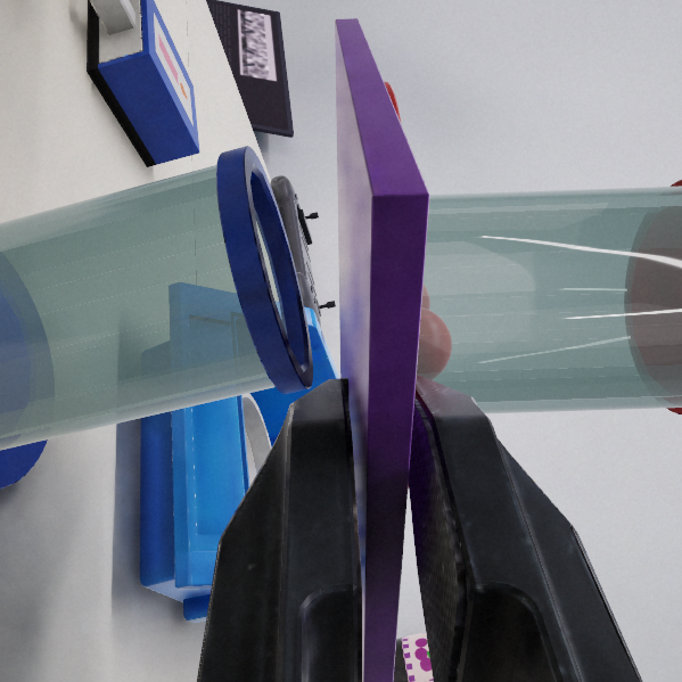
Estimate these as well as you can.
Relative to the camera, the blue box at [130, 55] sits at a depth of 287mm.
To center on the jar at [90, 288], the arm must translate left.
In this image, the point at [162, 150] sits on the gripper's left.
